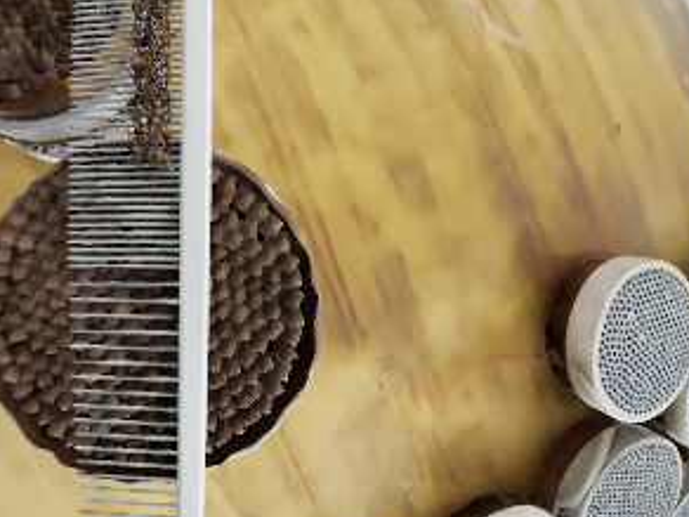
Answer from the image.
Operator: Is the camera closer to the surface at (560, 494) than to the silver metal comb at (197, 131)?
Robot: No
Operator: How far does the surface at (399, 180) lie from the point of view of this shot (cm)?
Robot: The camera is 27.7 cm from the surface at (399, 180).
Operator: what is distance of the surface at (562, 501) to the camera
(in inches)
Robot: 11.0 in or so.
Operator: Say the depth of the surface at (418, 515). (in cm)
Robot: Looks like 29.2 cm.
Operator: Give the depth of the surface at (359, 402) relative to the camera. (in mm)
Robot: Somewhere near 278 mm.
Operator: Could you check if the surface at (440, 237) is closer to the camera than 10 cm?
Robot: No
